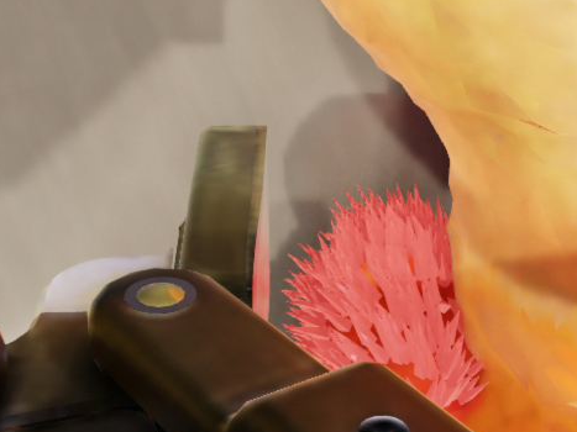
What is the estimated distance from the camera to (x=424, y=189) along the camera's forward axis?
208 millimetres

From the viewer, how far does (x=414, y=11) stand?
138 mm

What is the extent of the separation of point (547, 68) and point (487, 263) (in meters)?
0.029

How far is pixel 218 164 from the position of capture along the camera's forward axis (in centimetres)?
14.7

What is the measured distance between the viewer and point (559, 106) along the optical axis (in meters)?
0.137

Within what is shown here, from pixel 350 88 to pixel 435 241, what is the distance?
33 mm

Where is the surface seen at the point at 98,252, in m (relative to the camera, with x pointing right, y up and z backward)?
(-0.028, -0.005, -0.213)

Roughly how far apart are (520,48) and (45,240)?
99mm

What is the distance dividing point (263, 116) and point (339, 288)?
0.044 metres

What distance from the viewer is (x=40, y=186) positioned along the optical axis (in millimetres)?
210

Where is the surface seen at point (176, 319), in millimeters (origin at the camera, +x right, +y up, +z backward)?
(-9, -8, -114)

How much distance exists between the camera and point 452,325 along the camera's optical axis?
6.61 inches

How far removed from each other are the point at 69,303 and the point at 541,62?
0.048m

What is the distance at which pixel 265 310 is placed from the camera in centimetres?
15.3

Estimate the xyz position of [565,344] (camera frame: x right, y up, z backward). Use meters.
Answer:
(0.028, -0.013, -0.152)

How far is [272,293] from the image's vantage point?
0.702 ft

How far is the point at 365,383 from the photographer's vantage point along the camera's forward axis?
9.9cm
